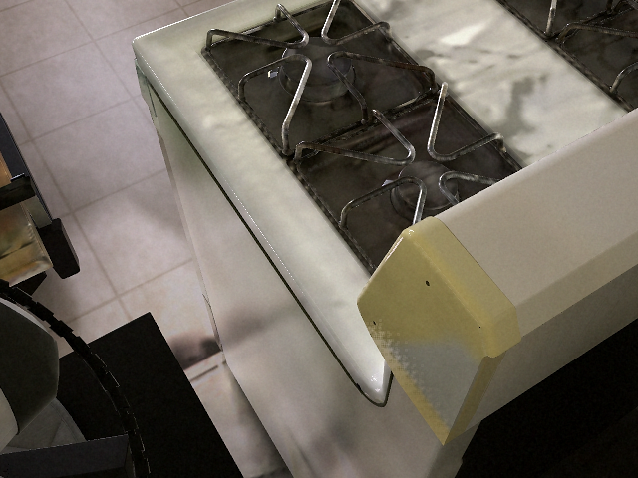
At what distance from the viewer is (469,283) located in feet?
1.250

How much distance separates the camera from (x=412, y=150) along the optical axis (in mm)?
750

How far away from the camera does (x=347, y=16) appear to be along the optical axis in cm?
95.8

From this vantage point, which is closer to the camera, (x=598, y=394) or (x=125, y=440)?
(x=125, y=440)

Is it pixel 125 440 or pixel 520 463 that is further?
pixel 520 463

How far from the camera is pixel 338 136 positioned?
0.812m

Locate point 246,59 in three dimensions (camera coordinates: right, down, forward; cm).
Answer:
(-9.4, -23.5, 91.8)

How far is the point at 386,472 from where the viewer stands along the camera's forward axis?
71.7cm

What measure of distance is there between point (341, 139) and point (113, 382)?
1.342ft

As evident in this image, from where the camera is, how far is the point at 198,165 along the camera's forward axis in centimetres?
85.7

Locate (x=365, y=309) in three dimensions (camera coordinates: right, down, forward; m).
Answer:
(0.035, 0.053, 0.525)

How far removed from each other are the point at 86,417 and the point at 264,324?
258 mm

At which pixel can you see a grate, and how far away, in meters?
(345,54), 0.840 meters

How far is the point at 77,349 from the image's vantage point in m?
0.502

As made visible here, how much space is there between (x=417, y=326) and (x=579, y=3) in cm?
71.9

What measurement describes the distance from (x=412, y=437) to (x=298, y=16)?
0.592m

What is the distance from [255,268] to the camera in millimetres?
834

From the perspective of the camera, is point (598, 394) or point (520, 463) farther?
point (520, 463)
